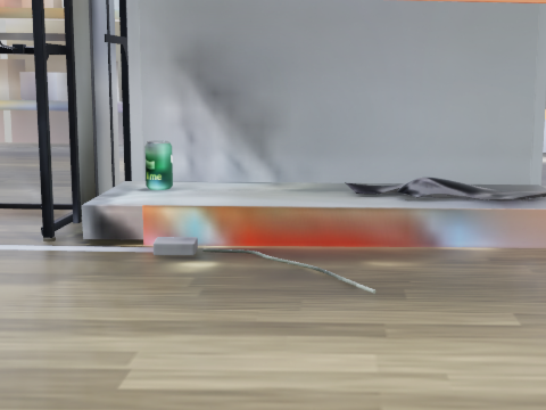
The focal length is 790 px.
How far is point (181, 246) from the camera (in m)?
1.609
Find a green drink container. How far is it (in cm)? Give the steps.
Location: (162, 156)
Opposite edges: (158, 143), (158, 190)
Apparent size = 190 − 143 = 47 px
Real size ≈ 11.3 cm
Distance from the camera = focal length × real size ÷ apparent size = 790 × 11.3 ÷ 47 = 189.9 cm
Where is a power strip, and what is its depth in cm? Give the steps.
Location: (190, 249)
Opposite edges: (153, 246), (197, 246)
Apparent size = 197 − 153 = 44 px
Real size ≈ 8.9 cm
Distance from the camera = focal length × real size ÷ apparent size = 790 × 8.9 ÷ 44 = 159.8 cm
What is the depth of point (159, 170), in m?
1.897
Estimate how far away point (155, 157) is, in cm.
189.1
